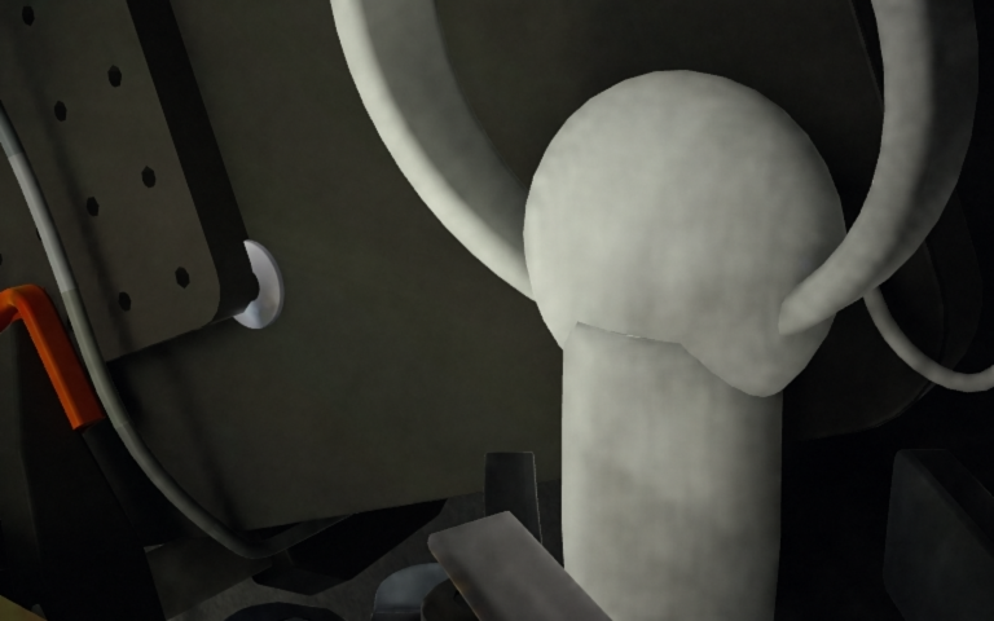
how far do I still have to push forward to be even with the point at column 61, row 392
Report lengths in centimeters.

13.9 cm

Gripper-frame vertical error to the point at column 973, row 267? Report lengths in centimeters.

2.4 cm up

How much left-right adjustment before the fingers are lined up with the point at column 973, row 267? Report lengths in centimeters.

5.3 cm to the right

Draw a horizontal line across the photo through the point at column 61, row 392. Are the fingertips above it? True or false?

false

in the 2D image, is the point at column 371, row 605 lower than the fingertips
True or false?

true

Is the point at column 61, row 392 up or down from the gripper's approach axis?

down

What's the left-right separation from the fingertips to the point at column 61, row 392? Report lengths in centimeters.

14.3 cm to the left

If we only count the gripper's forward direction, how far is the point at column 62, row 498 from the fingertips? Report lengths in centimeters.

12.3 cm

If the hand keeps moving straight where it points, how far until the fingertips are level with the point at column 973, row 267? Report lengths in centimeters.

4.3 cm

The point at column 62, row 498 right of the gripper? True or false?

false

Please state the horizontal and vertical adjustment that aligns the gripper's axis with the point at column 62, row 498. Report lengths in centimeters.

14.0 cm to the left and 5.7 cm down

